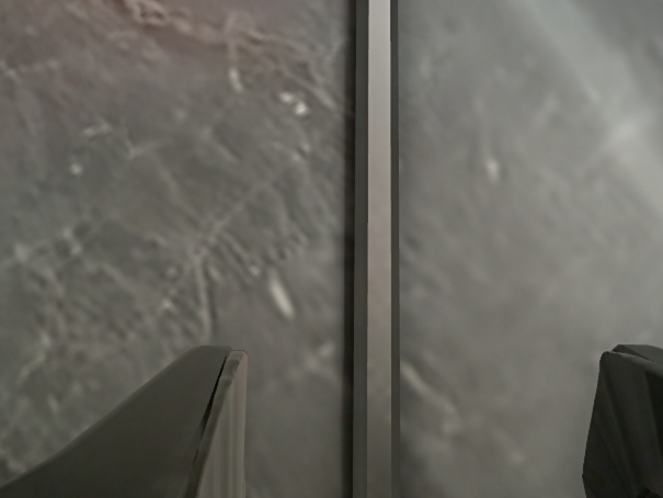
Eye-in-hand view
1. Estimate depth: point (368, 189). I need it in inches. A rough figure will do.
Approx. 4 in
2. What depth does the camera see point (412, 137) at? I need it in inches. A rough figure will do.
Approx. 5 in
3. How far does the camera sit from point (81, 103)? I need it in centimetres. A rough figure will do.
Approx. 12 cm
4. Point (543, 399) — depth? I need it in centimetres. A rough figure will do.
Approx. 11 cm
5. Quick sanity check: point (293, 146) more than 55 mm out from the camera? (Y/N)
Y
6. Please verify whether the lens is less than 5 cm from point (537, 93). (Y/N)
N
